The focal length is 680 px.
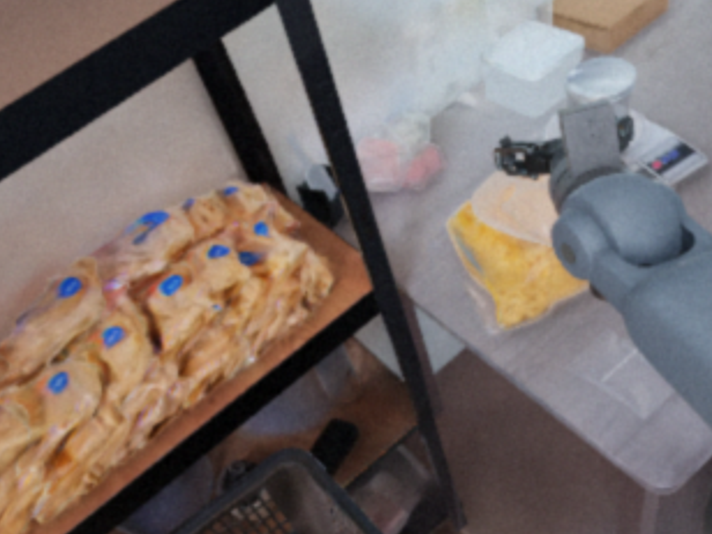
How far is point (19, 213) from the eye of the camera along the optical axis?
873 mm

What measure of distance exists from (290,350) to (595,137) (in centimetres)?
44.6

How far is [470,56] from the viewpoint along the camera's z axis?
50.34 inches

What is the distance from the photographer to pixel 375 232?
843 millimetres

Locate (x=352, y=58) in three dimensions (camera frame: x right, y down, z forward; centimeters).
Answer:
(-1.0, -34.0, 110.5)

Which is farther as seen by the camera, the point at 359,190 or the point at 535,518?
the point at 535,518

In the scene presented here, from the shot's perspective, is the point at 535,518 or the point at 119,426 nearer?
the point at 119,426

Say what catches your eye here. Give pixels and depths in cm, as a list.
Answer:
- black plastic basket (294,498): 88.0 cm

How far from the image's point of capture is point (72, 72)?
1.697ft

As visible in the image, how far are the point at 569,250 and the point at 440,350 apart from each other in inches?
46.40

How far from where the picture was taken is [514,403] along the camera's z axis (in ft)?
5.53

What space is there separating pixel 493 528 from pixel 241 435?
62.5cm

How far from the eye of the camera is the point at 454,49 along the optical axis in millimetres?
1243

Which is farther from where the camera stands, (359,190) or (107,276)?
(107,276)

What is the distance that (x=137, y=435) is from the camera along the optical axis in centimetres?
80.3

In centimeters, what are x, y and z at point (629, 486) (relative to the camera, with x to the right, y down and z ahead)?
(38.5, 31.3, 102.5)

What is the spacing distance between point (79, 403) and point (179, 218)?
26.2 centimetres

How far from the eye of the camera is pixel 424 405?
1143 millimetres
